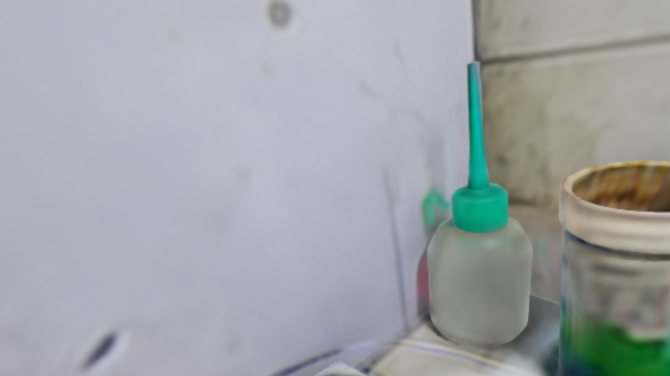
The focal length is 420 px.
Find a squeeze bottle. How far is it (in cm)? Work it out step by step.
Position in the image: (495, 289)
Endpoints: (480, 232), (480, 346)
Span in pixels = 346 - 232 = 114 px
Actual span ≈ 5.5 cm
Depth = focal length · actual span / span in pixels = 420 · 5.5 / 114 = 20.3 cm
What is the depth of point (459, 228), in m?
0.192
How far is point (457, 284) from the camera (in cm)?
19.0
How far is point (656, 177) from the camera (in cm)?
14.9
